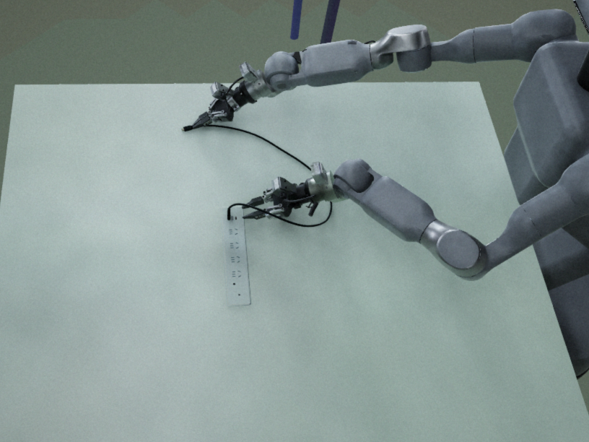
(1) Please report the distance between the lens and the white socket panel located at column 235, row 275. Use m.
Solution: Approx. 1.85 m
(2) Between the white socket panel located at column 235, row 275 and the surface at column 365, row 152, what's the distance in m?
Solution: Approx. 0.55 m
(3) From the camera, how far is the surface at column 365, row 152 in m?
Solution: Approx. 2.11 m
(4) Check whether the distance from the camera to the surface at column 201, row 124 is below 3.1 m. Return a boolean.
Solution: True
